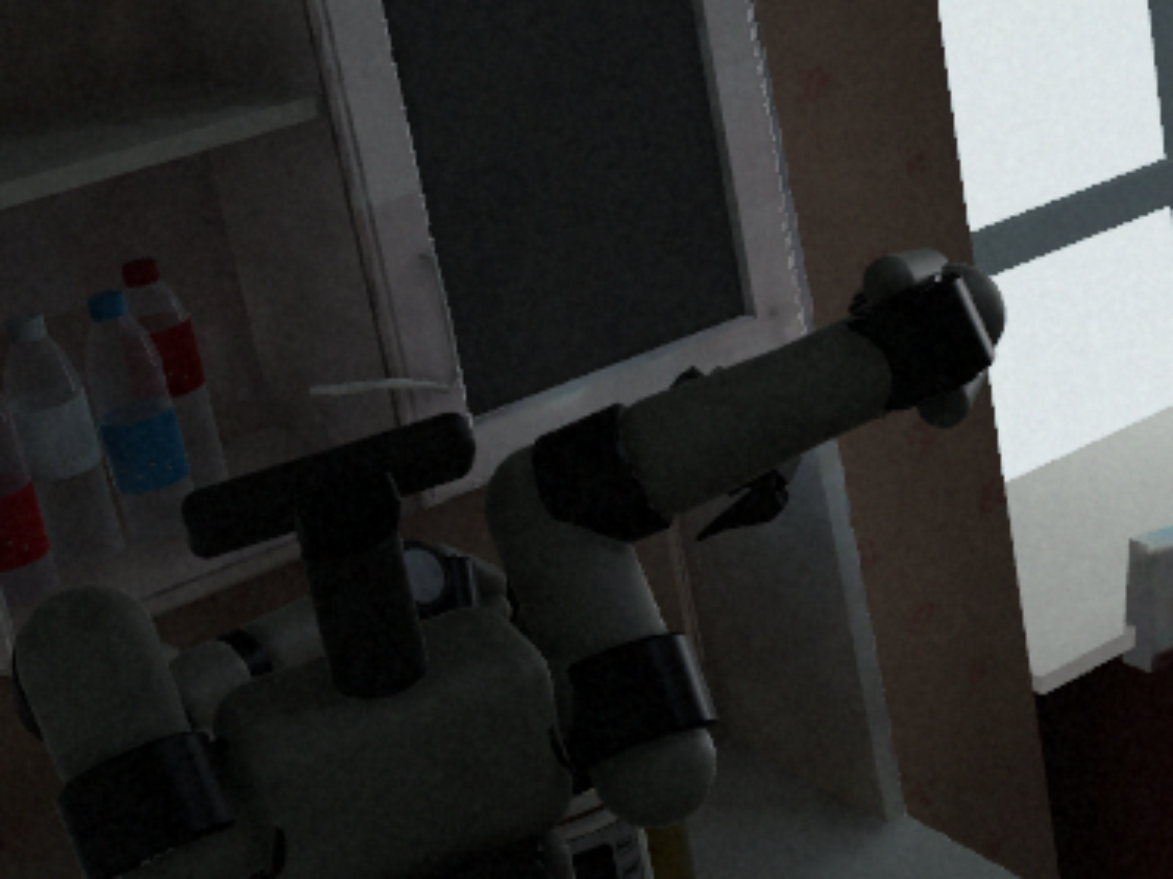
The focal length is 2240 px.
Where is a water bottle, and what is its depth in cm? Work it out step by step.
Position in the image: (117, 376)
Edges: (111, 319), (167, 543)
Span in pixels = sqrt((167 - 111)^2 + (543 - 319)^2) = 231 px
Physical span: about 19.4 cm
Distance from the camera = focal length * physical span / span in pixels = 2240 * 19.4 / 231 = 188.1 cm
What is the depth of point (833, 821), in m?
2.26
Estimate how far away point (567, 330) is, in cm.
194.3
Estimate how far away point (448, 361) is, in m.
1.87
